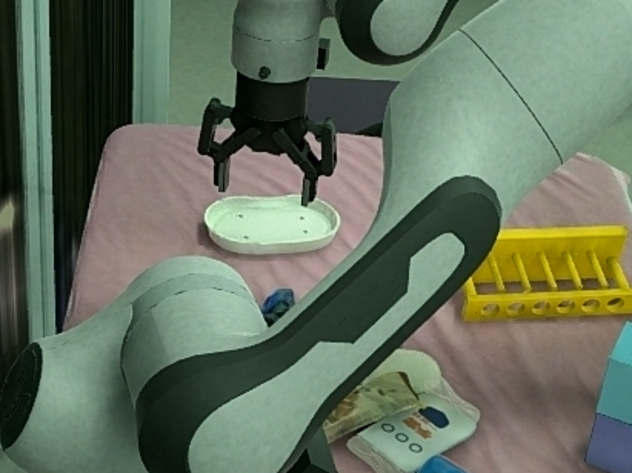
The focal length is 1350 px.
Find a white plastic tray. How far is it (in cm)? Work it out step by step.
Pixel: (232, 234)
Edge pixels: (207, 226), (339, 223)
Span in pixels = √((339 - 207)² + (226 - 223)²) = 132 px
Real span ≈ 16.4 cm
Depth = focal length · real span / span in pixels = 1350 · 16.4 / 132 = 167.7 cm
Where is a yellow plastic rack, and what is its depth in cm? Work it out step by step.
Pixel: (592, 260)
Edge pixels: (548, 228), (552, 316)
Span in pixels = √((552 - 548)² + (316 - 228)²) = 88 px
Real span ≈ 10.5 cm
Depth = focal length · real span / span in pixels = 1350 · 10.5 / 88 = 161.1 cm
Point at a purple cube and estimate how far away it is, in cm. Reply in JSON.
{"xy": [609, 452], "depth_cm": 136.2}
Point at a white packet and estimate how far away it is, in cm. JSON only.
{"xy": [439, 433], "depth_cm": 138.2}
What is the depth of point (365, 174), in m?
1.83
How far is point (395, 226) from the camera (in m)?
0.79
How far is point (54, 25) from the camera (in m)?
2.06
